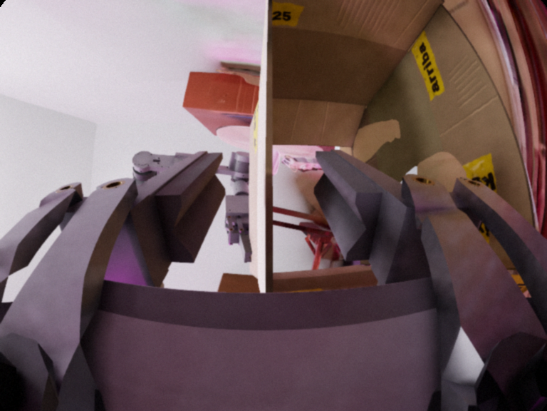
[INFO] sensor-to-spot at (x=398, y=397) distance (meters): 0.012
[INFO] sensor-to-spot at (x=383, y=156) distance (meters): 0.355
[INFO] sensor-to-spot at (x=219, y=183) distance (meters): 0.109
[INFO] sensor-to-spot at (x=439, y=0) distance (meters): 0.146
[INFO] sensor-to-spot at (x=332, y=112) distance (meters): 0.410
[INFO] sensor-to-spot at (x=205, y=223) distance (meters): 0.078
